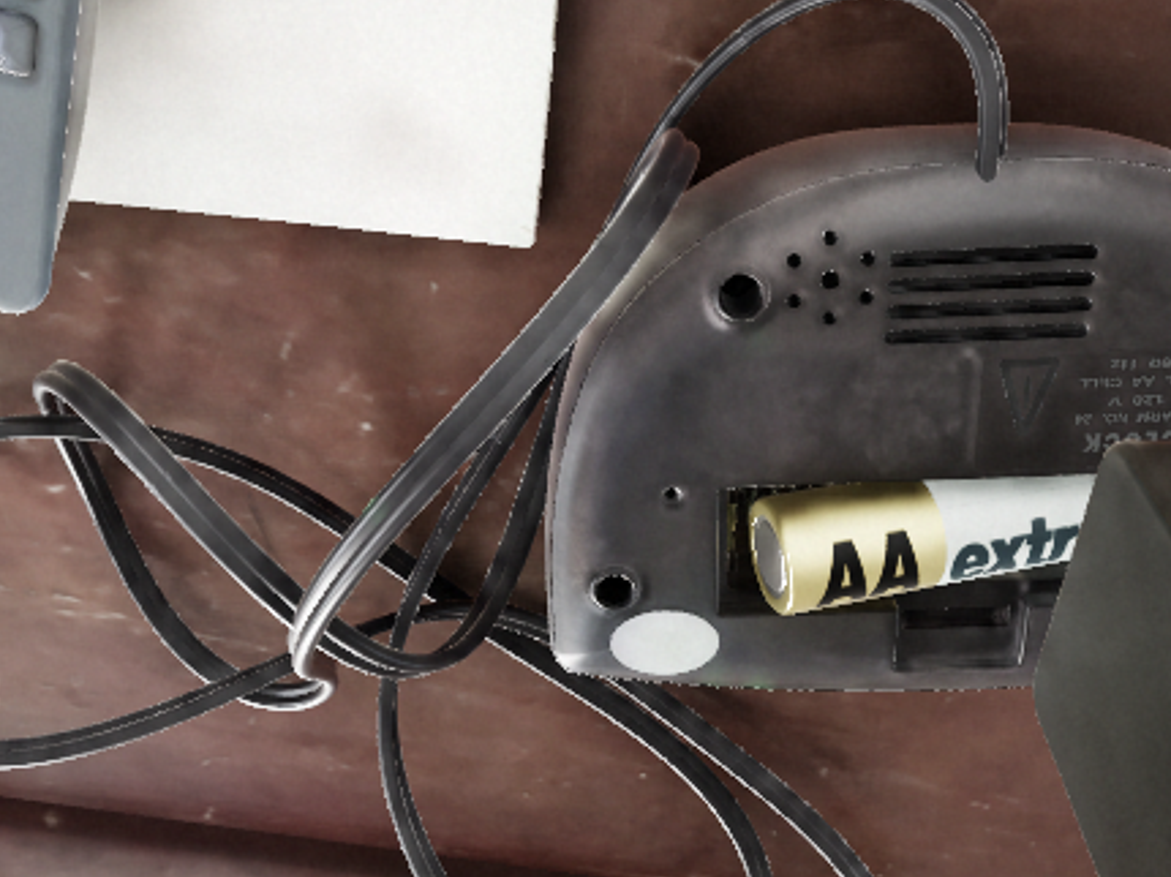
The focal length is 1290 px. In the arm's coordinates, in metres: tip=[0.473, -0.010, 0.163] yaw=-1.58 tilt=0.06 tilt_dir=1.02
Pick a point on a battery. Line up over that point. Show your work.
Battery: at (793, 548)
Going straight down, the gripper lands at: (566, 10)
Gap right in the picture ≈ 0.027 m
Gap up in the picture ≈ -0.045 m
Picture right, in the arm's axes = (cos(yaw), sin(yaw)) = (cos(-1.58), sin(-1.58)) = (-0.009, -1.000)
Picture up, in the arm's axes = (-sin(yaw), cos(yaw)) = (1.000, -0.009)
Move = gap right × picture right + gap up × picture up = 0.027 × (-0.009, -1.000) + (-0.045) × (1.000, -0.009) = (-0.045, -0.027) m
Goal = tip + move = (0.473, -0.010) + (-0.045, -0.027) = (0.428, -0.037) m
Distance to move = √((-0.045)² + (-0.027)²) = 0.052 m
Lined up already (within 0.02 m)? 0.052 ≥ 0.02, so no
